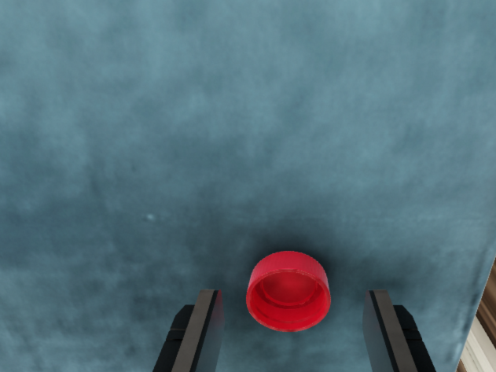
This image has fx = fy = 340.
Input: how much left or right till im lined up with the spot at column 72, row 28
Answer in millimeters.
Output: left: 67
Input: Lateral offset direction of the spot at column 210, row 163 relative to the TCP: left or right?
Output: left
Input: How far do the arm's fingertips sit from the red cap, in millimeters?
Output: 16
Input: Sideways adjustment for the spot at column 72, row 303, in millimeters?
Output: left: 98
